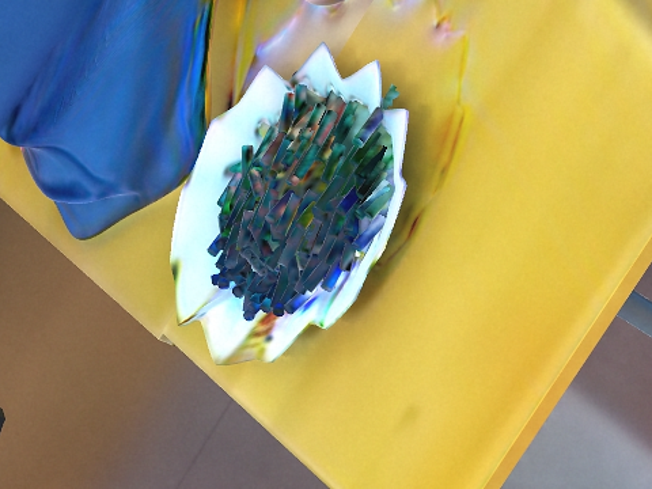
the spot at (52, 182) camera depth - 5.4 feet
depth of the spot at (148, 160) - 5.4 feet
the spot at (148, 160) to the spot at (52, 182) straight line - 0.2 feet
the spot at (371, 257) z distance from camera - 4.9 feet
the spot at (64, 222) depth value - 5.6 feet
